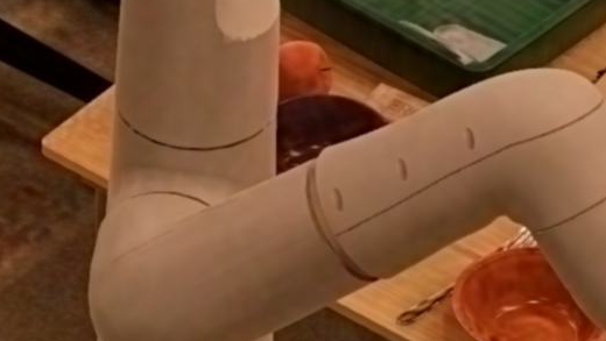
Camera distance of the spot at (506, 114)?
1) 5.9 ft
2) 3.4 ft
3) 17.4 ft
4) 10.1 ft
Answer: 4
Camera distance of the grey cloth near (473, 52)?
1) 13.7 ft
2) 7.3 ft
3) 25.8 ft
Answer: 1
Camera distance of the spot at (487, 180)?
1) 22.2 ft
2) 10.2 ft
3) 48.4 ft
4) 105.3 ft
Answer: 2
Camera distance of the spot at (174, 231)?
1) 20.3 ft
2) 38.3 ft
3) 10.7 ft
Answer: 3
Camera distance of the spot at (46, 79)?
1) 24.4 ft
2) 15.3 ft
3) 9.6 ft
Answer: 2
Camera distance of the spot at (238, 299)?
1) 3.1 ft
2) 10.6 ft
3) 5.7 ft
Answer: 2
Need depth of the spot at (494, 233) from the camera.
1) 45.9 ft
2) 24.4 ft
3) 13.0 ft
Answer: 3
